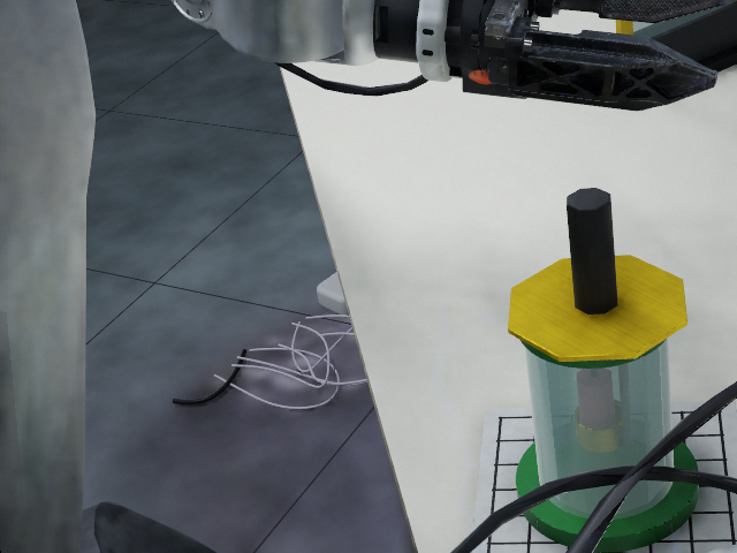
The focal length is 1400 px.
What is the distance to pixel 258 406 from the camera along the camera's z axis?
6.189 feet

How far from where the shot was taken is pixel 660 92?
537mm

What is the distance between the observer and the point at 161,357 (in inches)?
79.46

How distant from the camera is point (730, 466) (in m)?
0.546

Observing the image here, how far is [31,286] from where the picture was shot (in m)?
0.368

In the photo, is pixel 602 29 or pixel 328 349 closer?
pixel 602 29

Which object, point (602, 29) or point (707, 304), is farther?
point (602, 29)

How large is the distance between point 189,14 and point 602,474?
1.036 feet

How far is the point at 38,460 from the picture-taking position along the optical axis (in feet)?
1.311

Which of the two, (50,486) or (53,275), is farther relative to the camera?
(50,486)

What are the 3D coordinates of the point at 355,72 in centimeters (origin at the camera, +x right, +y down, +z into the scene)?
(-0.9, -13.6, 92.7)

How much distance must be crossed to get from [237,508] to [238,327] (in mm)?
397

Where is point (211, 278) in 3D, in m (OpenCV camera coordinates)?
(-0.246, 0.003, 2.182)

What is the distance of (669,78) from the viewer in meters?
0.537

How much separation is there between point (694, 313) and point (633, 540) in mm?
162

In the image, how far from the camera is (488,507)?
547 mm

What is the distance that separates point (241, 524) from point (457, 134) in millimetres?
967
